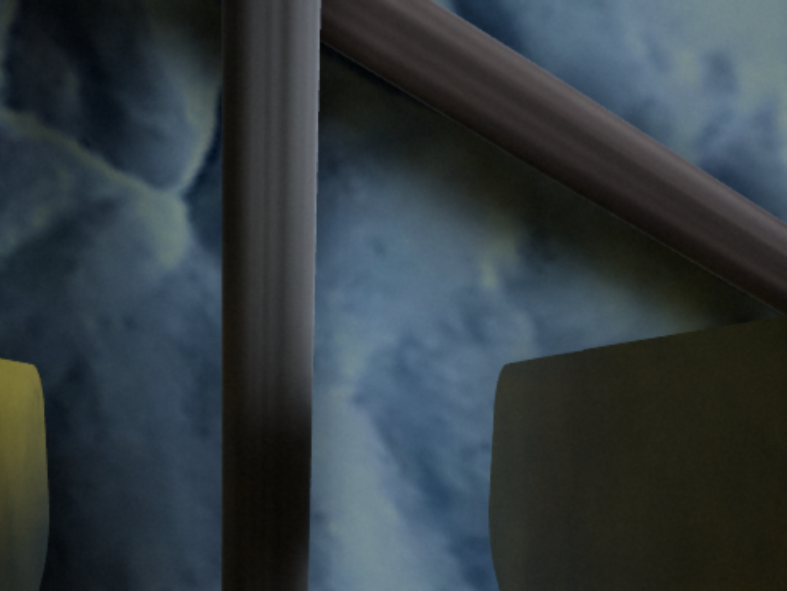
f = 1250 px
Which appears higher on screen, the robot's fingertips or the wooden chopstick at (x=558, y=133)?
In the shot, the wooden chopstick at (x=558, y=133) appears higher than the robot's fingertips.
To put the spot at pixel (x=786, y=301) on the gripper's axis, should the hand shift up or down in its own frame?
In the gripper's frame, the vertical direction toward the spot at pixel (x=786, y=301) is up.
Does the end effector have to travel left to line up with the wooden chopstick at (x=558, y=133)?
No.
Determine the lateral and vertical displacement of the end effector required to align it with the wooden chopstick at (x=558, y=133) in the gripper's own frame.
You'd move 21 millimetres to the right and 23 millimetres up.
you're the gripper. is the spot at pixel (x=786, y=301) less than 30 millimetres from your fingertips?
No.
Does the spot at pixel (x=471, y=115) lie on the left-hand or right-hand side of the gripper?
Right, judging by the image.
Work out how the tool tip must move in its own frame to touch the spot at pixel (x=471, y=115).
The TCP reaches the spot at pixel (x=471, y=115) after a tool-frame translation of 15 millimetres to the right, 24 millimetres up and 5 millimetres forward.
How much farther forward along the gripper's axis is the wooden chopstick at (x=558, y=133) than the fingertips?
5 millimetres ahead.
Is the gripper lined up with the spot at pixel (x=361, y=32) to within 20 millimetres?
No.
